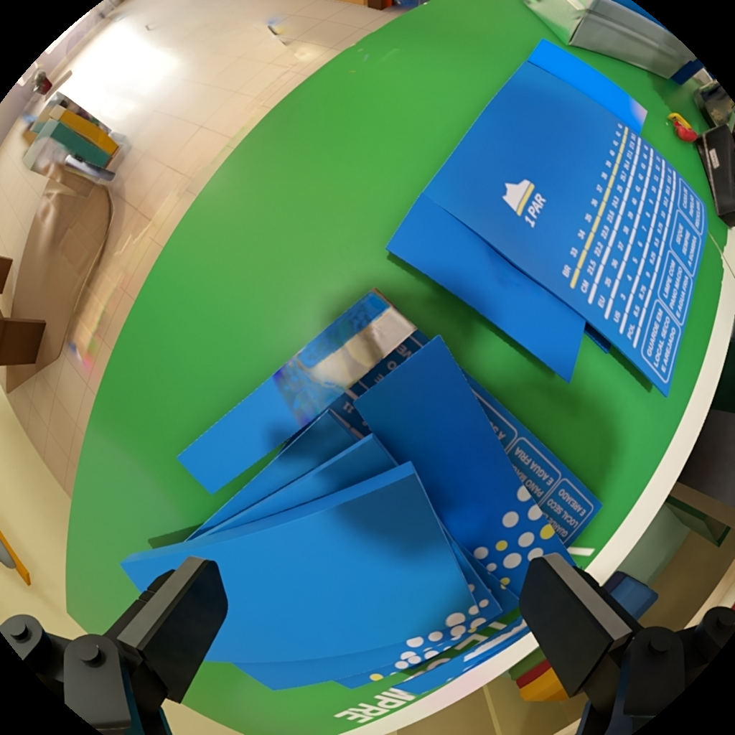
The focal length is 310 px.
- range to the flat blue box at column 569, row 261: 21.5 centimeters
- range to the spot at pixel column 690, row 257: 20.1 centimeters
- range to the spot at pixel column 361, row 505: 17.8 centimeters
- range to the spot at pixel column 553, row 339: 20.7 centimeters
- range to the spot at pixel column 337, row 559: 18.1 centimeters
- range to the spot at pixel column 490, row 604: 21.4 centimeters
